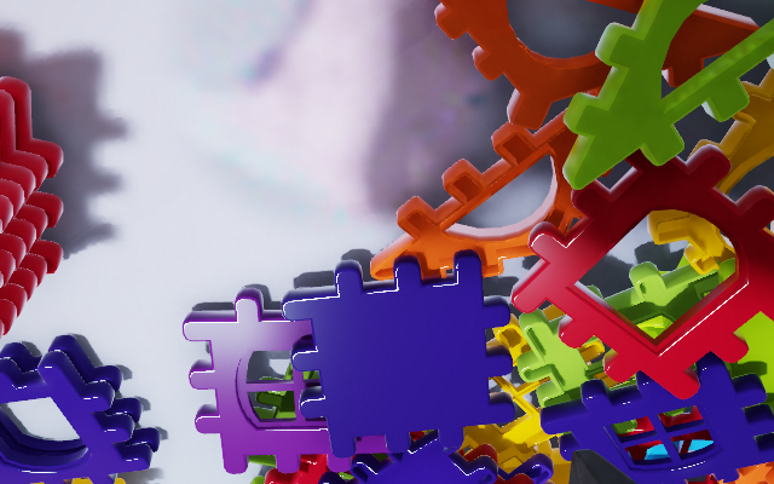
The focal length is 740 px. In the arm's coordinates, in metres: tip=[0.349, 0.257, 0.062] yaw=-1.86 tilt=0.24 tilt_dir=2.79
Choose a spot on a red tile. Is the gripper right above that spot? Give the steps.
Red tile: at (18, 156)
Going straight down, the gripper lands at: (368, 198)
Gap right in the image ≈ -0.071 m
Gap up in the image ≈ 0.017 m
Image right, in the arm's axes = (cos(yaw), sin(yaw)) = (cos(-1.86), sin(-1.86)) = (-0.285, -0.958)
Image up, in the arm's axes = (-sin(yaw), cos(yaw)) = (0.958, -0.285)
Move = gap right × image right + gap up × image up = -0.071 × (-0.285, -0.958) + 0.017 × (0.958, -0.285) = (0.037, 0.063) m
New position = tip + move = (0.349, 0.257) + (0.037, 0.063) = (0.386, 0.320) m
Length of the move = √(0.037² + 0.063²) = 0.073 m
Lined up (within 0.02 m)? 0.073 ≥ 0.02, so no
